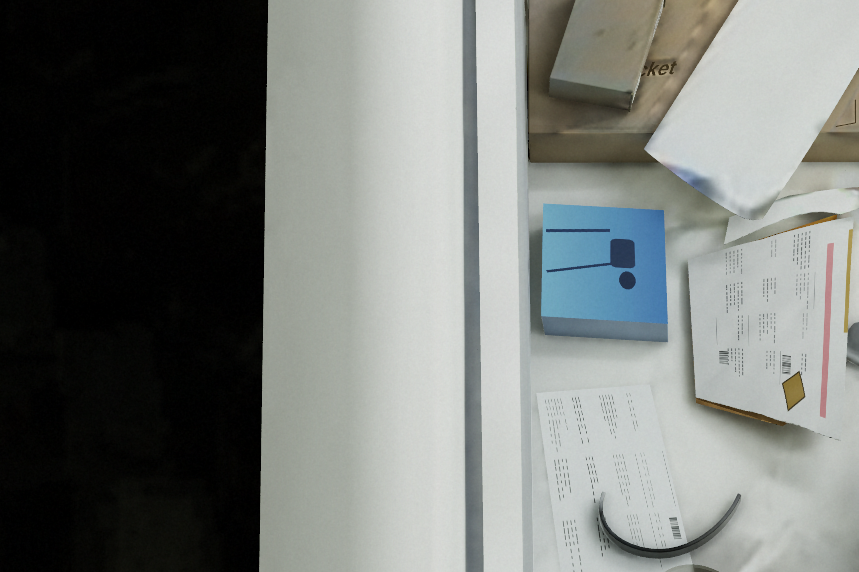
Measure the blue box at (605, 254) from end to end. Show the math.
True span ≈ 13.8 cm
Edges: (603, 338), (607, 207)
Span in pixels = √((607 - 603)² + (338 - 207)²) = 131 px
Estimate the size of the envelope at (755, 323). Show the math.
True span ≈ 16.3 cm
Edges: (691, 320), (847, 328)
Span in pixels = √((847 - 691)² + (328 - 320)²) = 156 px
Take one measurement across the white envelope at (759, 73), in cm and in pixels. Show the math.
True span ≈ 14.6 cm
Edges: (711, 43), (828, 117)
Span in pixels = √((828 - 711)² + (117 - 43)²) = 138 px
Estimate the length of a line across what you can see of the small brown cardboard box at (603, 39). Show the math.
True span ≈ 9.0 cm
Edges: (566, 27), (647, 54)
Span in pixels = √((647 - 566)² + (54 - 27)²) = 85 px
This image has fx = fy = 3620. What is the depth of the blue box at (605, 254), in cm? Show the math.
Distance = focal length · true span / span in pixels = 3620 · 13.8 / 131 = 381.3 cm
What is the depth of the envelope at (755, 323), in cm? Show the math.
Distance = focal length · true span / span in pixels = 3620 · 16.3 / 156 = 378.2 cm
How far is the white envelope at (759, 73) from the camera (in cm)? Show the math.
Distance = focal length · true span / span in pixels = 3620 · 14.6 / 138 = 383.0 cm
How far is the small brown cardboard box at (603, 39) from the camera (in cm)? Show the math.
Distance = focal length · true span / span in pixels = 3620 · 9.0 / 85 = 383.3 cm
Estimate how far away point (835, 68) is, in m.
3.775
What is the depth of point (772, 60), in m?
3.774
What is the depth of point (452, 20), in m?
3.103
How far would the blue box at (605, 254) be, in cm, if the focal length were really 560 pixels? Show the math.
Distance = focal length · true span / span in pixels = 560 · 13.8 / 131 = 59.0 cm
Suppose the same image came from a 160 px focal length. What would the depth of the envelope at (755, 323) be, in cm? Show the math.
Distance = focal length · true span / span in pixels = 160 · 16.3 / 156 = 16.7 cm
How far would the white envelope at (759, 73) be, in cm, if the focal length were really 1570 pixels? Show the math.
Distance = focal length · true span / span in pixels = 1570 · 14.6 / 138 = 166.1 cm
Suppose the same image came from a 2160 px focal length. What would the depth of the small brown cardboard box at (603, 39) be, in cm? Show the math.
Distance = focal length · true span / span in pixels = 2160 · 9.0 / 85 = 228.7 cm
